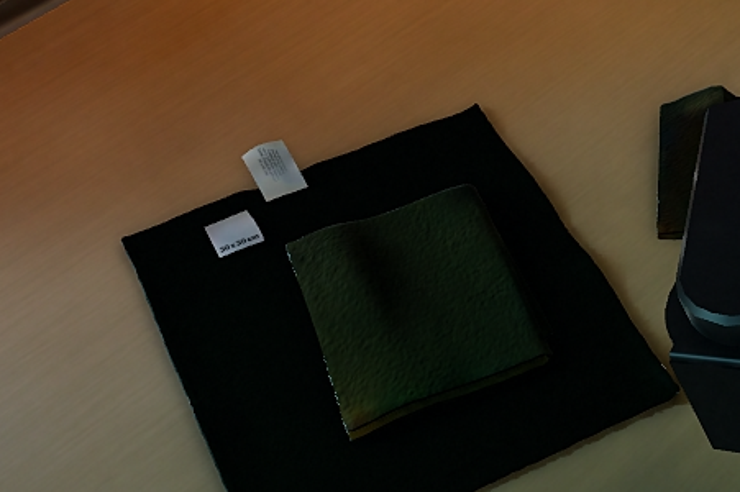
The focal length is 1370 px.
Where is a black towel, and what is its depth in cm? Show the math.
Position in the image: (197, 292)
Endpoints: (188, 401), (567, 230)
Size in the image = sqrt((567 - 188)^2 + (401 - 230)^2) = 416 px
Real size ≈ 30.6 cm
Depth = focal length * real size / size in the image = 1370 * 30.6 / 416 = 100.8 cm
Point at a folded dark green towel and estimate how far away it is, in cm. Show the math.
Position in the image: (376, 299)
Endpoints: (320, 342), (516, 265)
Size in the image = sqrt((516 - 320)^2 + (342 - 265)^2) = 211 px
Real size ≈ 15.4 cm
Depth = focal length * real size / size in the image = 1370 * 15.4 / 211 = 100.0 cm
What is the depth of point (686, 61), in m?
1.164
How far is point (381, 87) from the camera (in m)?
1.144
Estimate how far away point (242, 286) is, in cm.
100.3
